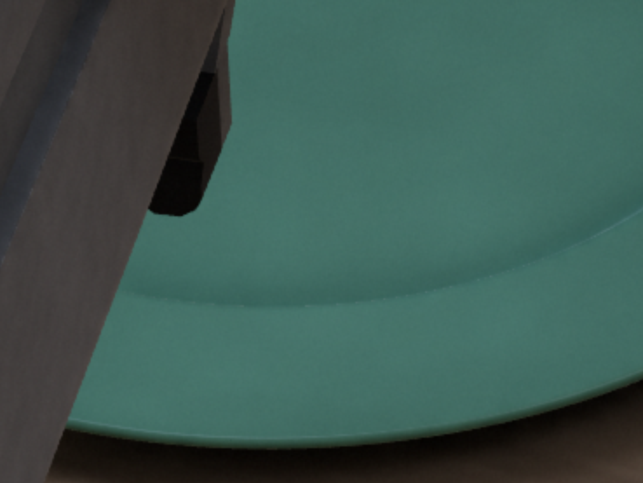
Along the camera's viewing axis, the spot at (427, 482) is 59.1 cm out.
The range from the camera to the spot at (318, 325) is 59.7 cm.
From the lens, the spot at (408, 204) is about 62.7 cm away.
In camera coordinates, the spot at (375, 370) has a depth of 58.9 cm.
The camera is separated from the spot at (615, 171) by 63.1 cm.
